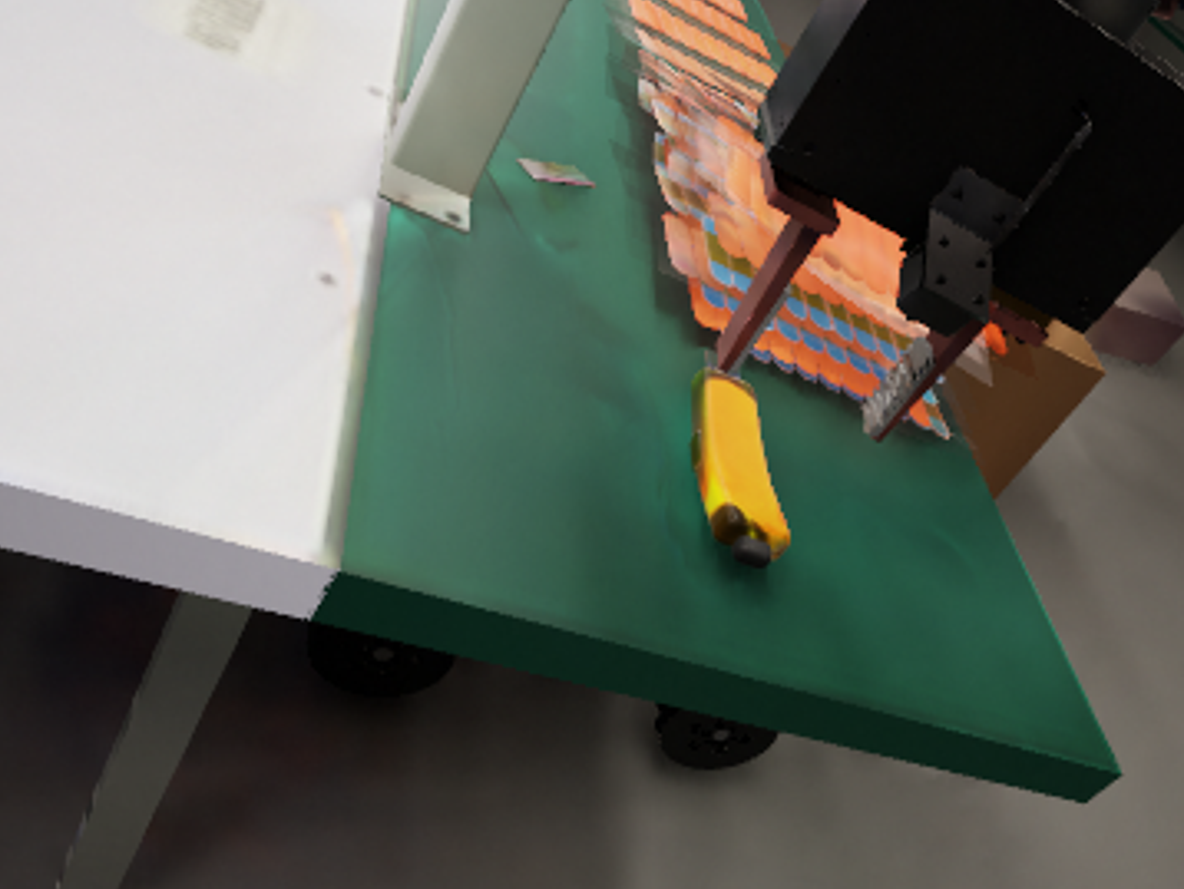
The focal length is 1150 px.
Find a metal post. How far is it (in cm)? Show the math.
Position in the image: (448, 90)
Edges: (416, 72), (512, 114)
Size in pixels = √((512 − 416)² + (114 − 72)²) = 105 px
True size ≈ 5.1 cm
Depth = focal length × true size ÷ size in pixels = 1150 × 5.1 ÷ 105 = 55.9 cm
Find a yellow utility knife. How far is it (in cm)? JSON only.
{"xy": [735, 434], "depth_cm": 49.8}
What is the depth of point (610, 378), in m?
0.507
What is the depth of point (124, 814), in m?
0.847
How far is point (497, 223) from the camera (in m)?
0.553
